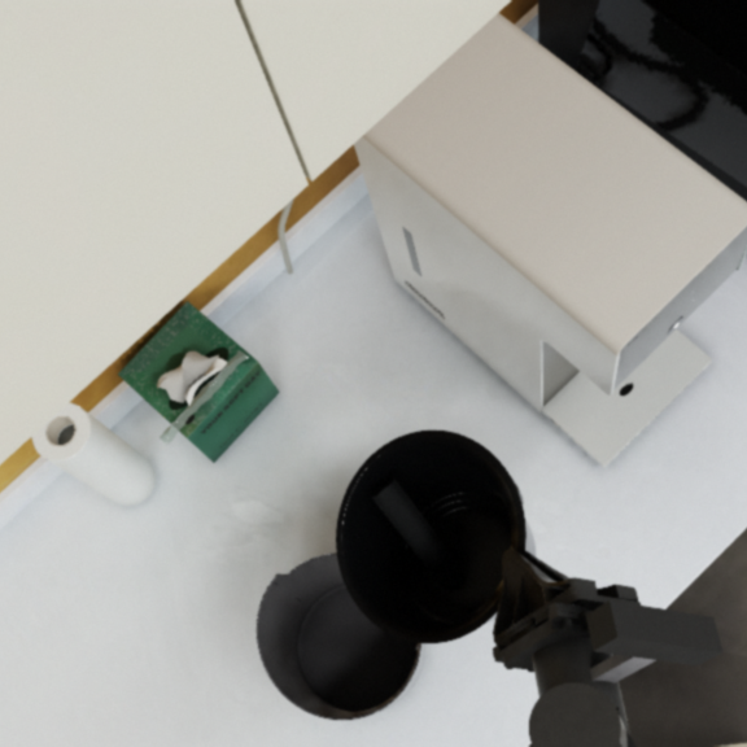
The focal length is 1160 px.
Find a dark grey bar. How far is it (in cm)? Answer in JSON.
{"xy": [428, 544], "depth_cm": 104.0}
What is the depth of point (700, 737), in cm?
196.9
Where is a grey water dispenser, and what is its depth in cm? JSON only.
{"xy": [479, 183], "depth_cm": 101.1}
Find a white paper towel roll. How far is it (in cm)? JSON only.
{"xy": [131, 480], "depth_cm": 131.5}
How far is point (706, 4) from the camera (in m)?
1.103
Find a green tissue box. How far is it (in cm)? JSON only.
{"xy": [208, 414], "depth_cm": 127.7}
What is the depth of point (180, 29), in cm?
50.9
